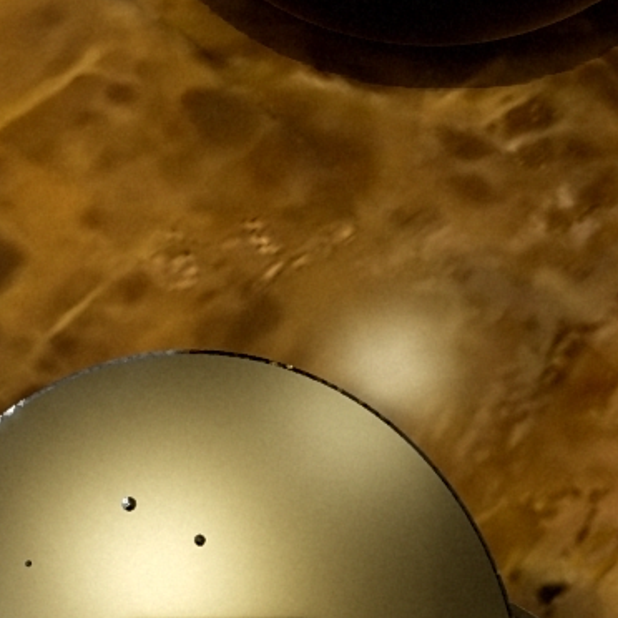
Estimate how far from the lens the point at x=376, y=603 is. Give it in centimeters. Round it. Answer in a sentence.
The depth of the point at x=376, y=603 is 9cm.
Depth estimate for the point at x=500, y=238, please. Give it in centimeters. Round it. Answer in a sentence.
From the viewpoint of this photo, the point at x=500, y=238 is 17cm away.
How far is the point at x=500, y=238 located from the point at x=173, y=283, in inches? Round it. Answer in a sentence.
The actual distance between the point at x=500, y=238 and the point at x=173, y=283 is close to 3in.
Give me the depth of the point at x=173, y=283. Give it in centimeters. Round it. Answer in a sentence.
Measured from the camera, the point at x=173, y=283 is 15cm away.
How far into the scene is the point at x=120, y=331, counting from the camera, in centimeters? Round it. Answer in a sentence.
The point at x=120, y=331 sits 14cm from the camera.
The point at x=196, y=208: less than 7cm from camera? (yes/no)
No
